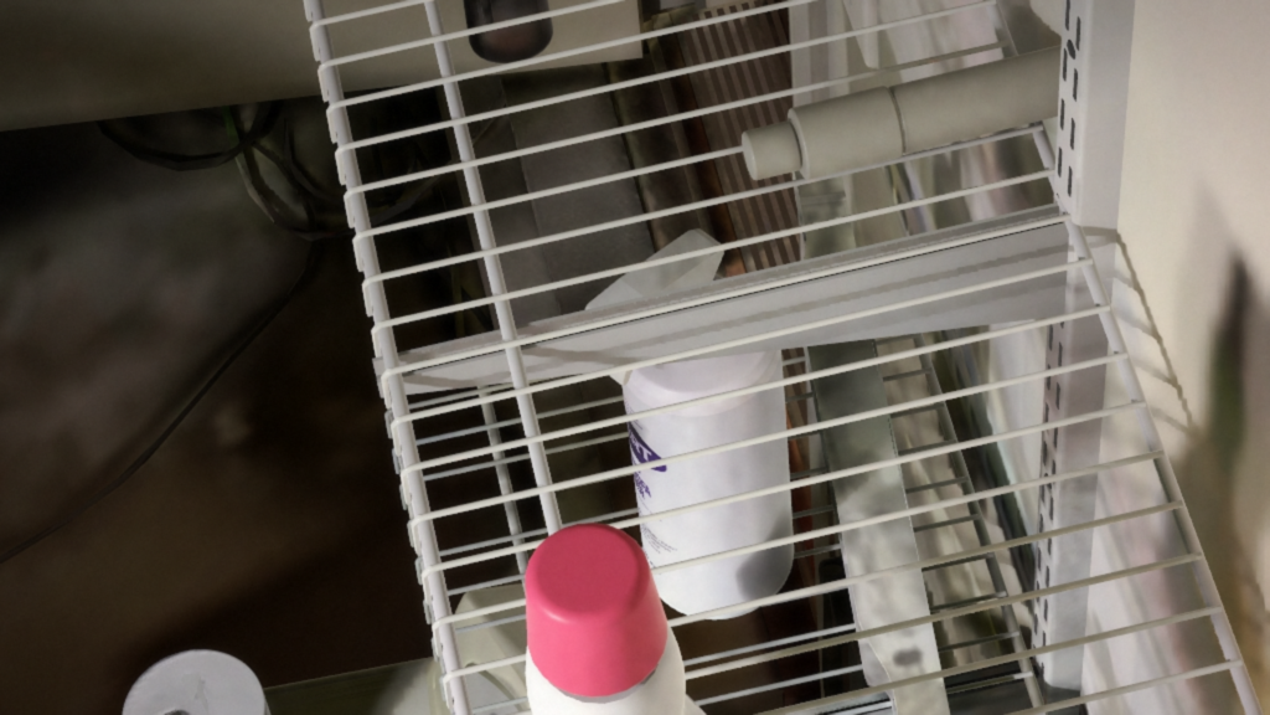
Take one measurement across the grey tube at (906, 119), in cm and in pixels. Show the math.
Actual size ≈ 2.9 cm
Opposite edges: (898, 84), (915, 151)
Apparent size = √((915 − 898)² + (151 − 84)²) = 69 px
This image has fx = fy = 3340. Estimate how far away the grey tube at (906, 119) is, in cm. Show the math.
Depth = focal length × actual size / apparent size = 3340 × 2.9 / 69 = 140.4 cm
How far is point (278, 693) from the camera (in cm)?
211.8
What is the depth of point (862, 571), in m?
1.745
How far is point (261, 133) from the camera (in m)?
3.578
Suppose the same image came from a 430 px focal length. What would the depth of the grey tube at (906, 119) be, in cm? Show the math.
Depth = focal length × actual size / apparent size = 430 × 2.9 / 69 = 18.1 cm
